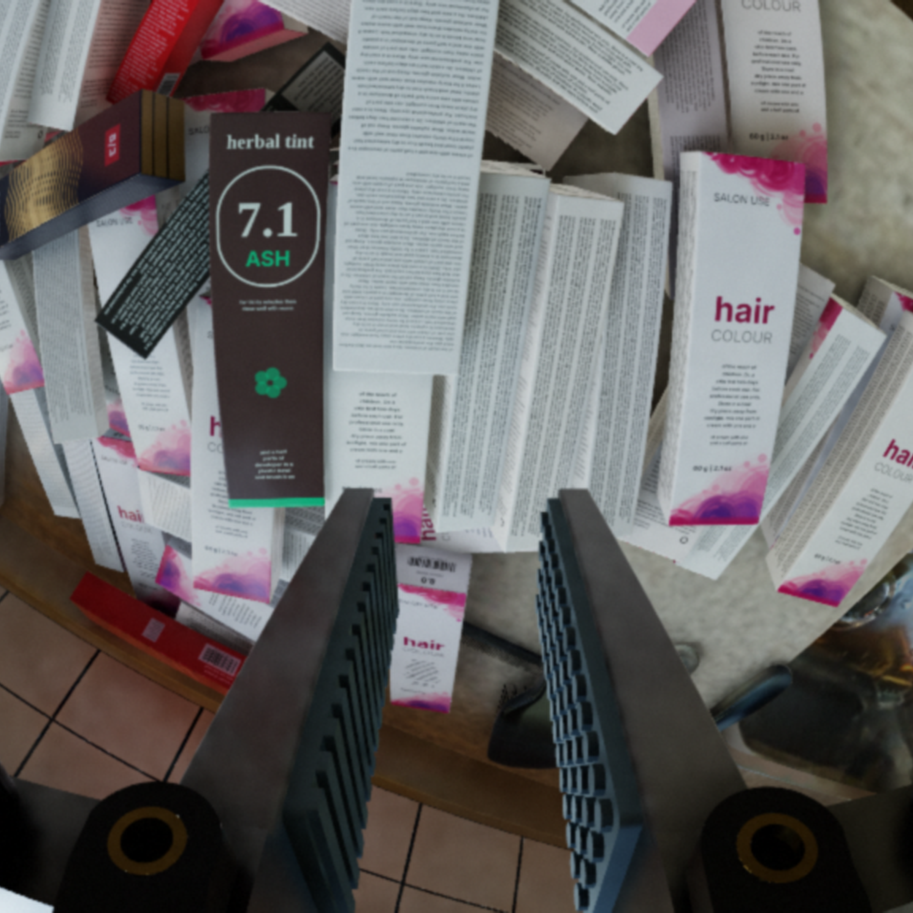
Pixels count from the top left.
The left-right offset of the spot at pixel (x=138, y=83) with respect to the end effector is 153 millimeters left.
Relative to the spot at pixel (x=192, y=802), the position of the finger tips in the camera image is higher.
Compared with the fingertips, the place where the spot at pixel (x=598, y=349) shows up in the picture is higher.
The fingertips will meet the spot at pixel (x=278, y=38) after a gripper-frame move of 91 millimeters left, 144 millimeters up and 218 millimeters forward.
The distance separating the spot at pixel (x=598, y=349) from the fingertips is 175 millimeters.
